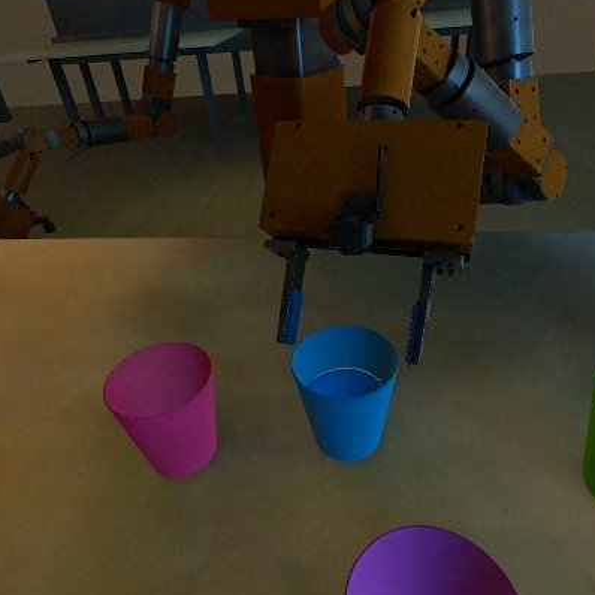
Which sits in front relative to the camera, the surface at (576, 398) or the surface at (485, 11)? Answer in a sentence.
Comparing how far the surface at (576, 398) and the surface at (485, 11) are from the camera, the nearer is the surface at (576, 398).
Which is the closer of the two, the surface at (506, 30) or the surface at (15, 564)? Answer in a sentence.
In the comparison between the surface at (506, 30) and the surface at (15, 564), the closer to the camera is the surface at (15, 564).
When you look at this photo, can you tell me which of the two, the blue cup at (341, 389) or the surface at (479, 177), is positioned farther away from the camera that took it? Answer in a sentence.
Depth comparison of the blue cup at (341, 389) and the surface at (479, 177): the farther is the blue cup at (341, 389).
Looking at this photo, what's the depth of the pink cup at (171, 389) (cm)? A rough figure will do. Answer in a sentence.
In this image, the depth of the pink cup at (171, 389) is roughly 39 centimeters.
Let me check the distance from the surface at (183, 245) to the surface at (506, 30). Measure in cm. A rough figure will do. Answer in a sentence.
The segment joining the surface at (183, 245) and the surface at (506, 30) has a length of 49 centimeters.
Depth comparison between the surface at (452, 284) and the surface at (183, 245): which is farther? Answer in a sentence.
Given the surface at (452, 284) and the surface at (183, 245), the farther one from the lens is the surface at (183, 245).
Please determine how far apart the surface at (576, 398) and the blue cup at (341, 389) are. Measure in cm. A rough figure will do. Answer in a sentence.
A straight line from the surface at (576, 398) to the blue cup at (341, 389) would be 20 centimeters long.
